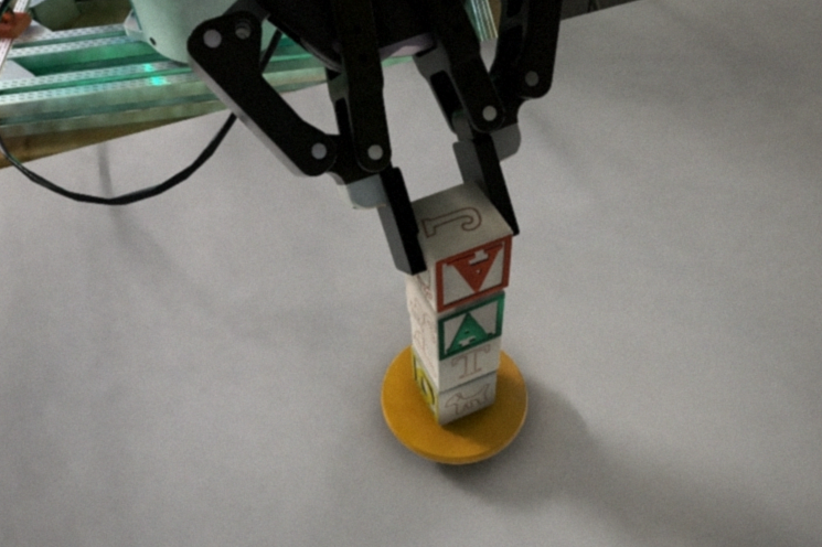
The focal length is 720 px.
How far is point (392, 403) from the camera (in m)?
0.359
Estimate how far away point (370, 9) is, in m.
0.229
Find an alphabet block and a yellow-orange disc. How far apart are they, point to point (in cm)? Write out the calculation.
Alphabet block: pixel (448, 217), depth ≈ 25.3 cm
Yellow-orange disc: pixel (415, 418), depth ≈ 35.2 cm
Offset in the image plane ≈ 8.7 cm
Depth offset = 35.2 - 25.3 = 9.9 cm
Total distance = sqrt(offset in the image plane^2 + depth offset^2) = sqrt(8.7^2 + 9.9^2) = 13.2 cm
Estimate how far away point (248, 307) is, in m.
0.431
